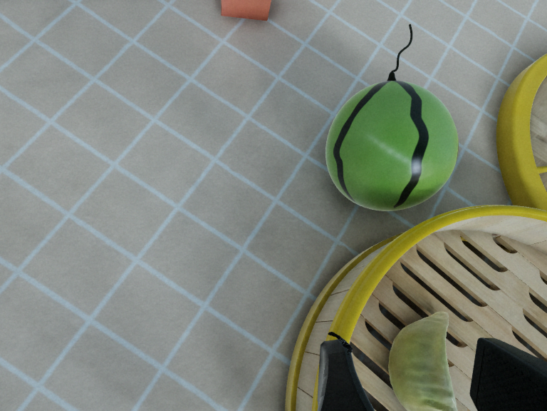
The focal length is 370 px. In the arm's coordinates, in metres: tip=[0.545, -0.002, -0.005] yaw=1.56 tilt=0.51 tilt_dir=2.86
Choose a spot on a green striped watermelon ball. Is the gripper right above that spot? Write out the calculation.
Green striped watermelon ball: at (377, 155)
Where the gripper would land: (321, 345)
Error right in the image: about 0.023 m
Error up in the image: about 0.092 m
Image right, in the arm's axes = (cos(yaw), sin(yaw)) = (cos(1.56), sin(1.56)) = (0.011, 1.000)
Image up, in the arm's axes = (-sin(yaw), cos(yaw)) = (-1.000, 0.011)
Move = error right * image right + error up * image up = 0.023 * (0.011, 1.000) + 0.092 * (-1.000, 0.011) = (-0.092, 0.024) m
New position = tip + move = (0.545, -0.002) + (-0.092, 0.024) = (0.453, 0.022) m
Length of the move = sqrt((-0.092)^2 + 0.024^2) = 0.095 m
Lined up (within 0.02 m)? 0.095 >= 0.02, so no
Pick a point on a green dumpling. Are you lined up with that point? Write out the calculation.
Green dumpling: at (424, 341)
Where the gripper would land: (321, 345)
Error right in the image: about 0.047 m
Error up in the image: about 0.002 m
Image right, in the arm's axes = (cos(yaw), sin(yaw)) = (cos(1.56), sin(1.56)) = (0.011, 1.000)
Image up, in the arm's axes = (-sin(yaw), cos(yaw)) = (-1.000, 0.011)
Move = error right * image right + error up * image up = 0.047 * (0.011, 1.000) + 0.002 * (-1.000, 0.011) = (-0.001, 0.047) m
New position = tip + move = (0.545, -0.002) + (-0.001, 0.047) = (0.544, 0.045) m
Length of the move = sqrt((-0.001)^2 + 0.047^2) = 0.047 m
Lined up (within 0.02 m)? 0.047 >= 0.02, so no
